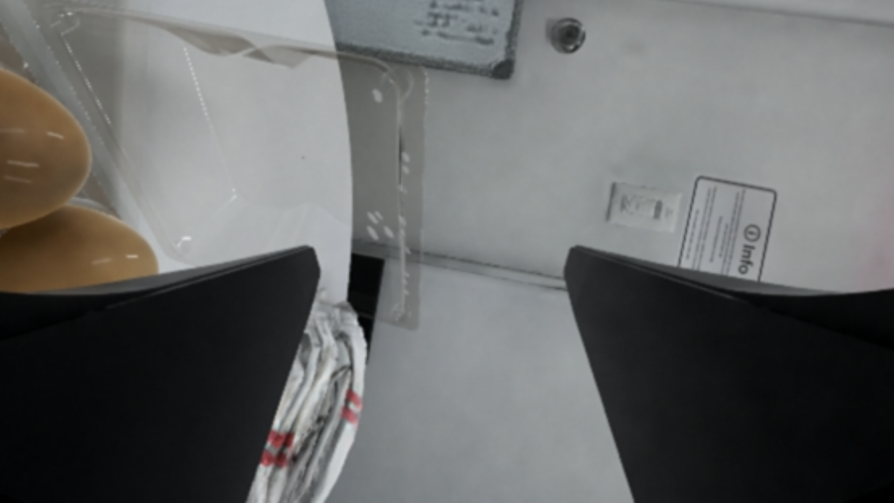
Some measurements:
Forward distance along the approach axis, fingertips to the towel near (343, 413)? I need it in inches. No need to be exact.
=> 3 in along the approach axis.
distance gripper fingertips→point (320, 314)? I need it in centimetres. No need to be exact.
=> Something like 32 cm.
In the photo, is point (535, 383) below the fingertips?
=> Yes.
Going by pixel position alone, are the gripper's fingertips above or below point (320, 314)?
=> In the image, the gripper's fingertips are above point (320, 314).
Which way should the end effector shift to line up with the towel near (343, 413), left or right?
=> Left, judging by the image.
